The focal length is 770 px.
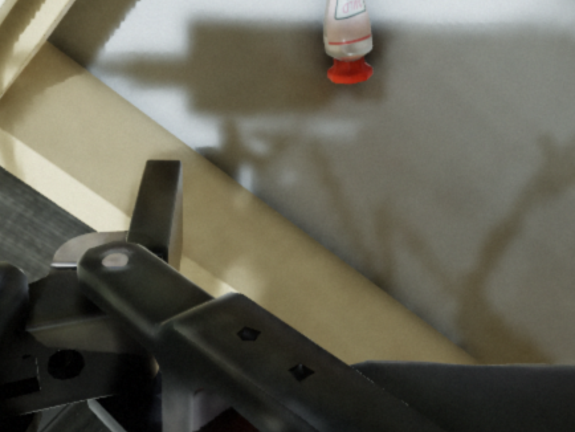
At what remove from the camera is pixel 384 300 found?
1.190 feet

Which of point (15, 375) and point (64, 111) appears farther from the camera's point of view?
point (64, 111)

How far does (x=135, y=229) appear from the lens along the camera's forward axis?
0.416ft

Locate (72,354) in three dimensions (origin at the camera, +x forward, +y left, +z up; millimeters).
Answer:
(114, 32, -21)

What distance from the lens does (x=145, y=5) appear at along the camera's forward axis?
0.975 feet

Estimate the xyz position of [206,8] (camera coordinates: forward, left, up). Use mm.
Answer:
(299, 32, 82)

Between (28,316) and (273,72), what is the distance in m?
0.22

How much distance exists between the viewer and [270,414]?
0.08 metres

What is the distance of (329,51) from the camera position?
294mm

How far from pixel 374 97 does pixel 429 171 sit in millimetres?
44

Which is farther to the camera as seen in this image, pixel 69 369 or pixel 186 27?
pixel 186 27

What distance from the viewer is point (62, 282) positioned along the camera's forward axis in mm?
117

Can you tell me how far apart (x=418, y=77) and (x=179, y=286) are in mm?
230

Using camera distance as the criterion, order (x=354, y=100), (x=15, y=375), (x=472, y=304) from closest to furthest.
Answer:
(x=15, y=375), (x=354, y=100), (x=472, y=304)

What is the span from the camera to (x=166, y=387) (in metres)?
0.10

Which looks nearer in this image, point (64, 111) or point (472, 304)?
point (64, 111)

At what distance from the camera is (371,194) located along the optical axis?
34.3cm

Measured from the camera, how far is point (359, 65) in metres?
0.30

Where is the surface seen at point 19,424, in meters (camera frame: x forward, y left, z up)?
(0.113, 0.040, -0.031)

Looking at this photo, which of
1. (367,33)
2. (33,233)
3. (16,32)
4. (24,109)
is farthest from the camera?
(33,233)

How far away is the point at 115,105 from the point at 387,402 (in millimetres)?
245

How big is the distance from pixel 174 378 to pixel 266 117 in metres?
0.23

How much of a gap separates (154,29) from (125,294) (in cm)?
21.7
